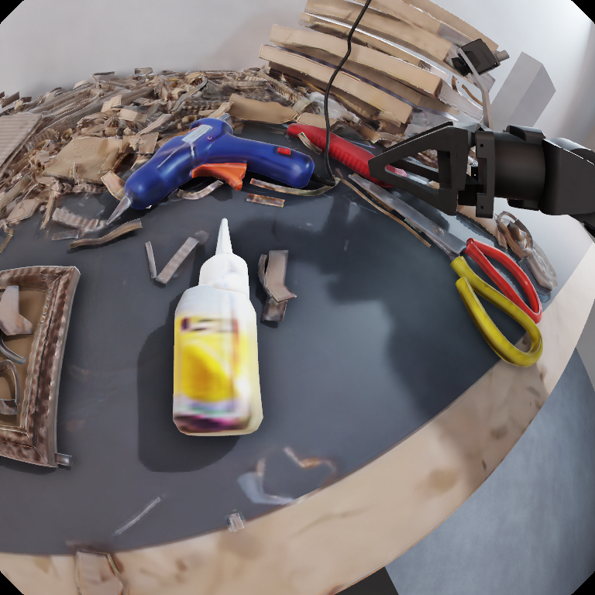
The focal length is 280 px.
the blue hot glue gun at 218,153 depth value (mm) = 168
the point at 396,204 depth value (mm) = 213
the short offcut at 175,263 depth value (mm) = 137
the point at 133,287 depth value (mm) = 126
the point at 93,346 depth value (mm) = 104
the point at 398,148 depth value (mm) = 183
more remote of the point at 446,119 and the point at 5,249 = point at 446,119
line length the short offcut at 175,263 to the point at 446,119 (mm) = 363
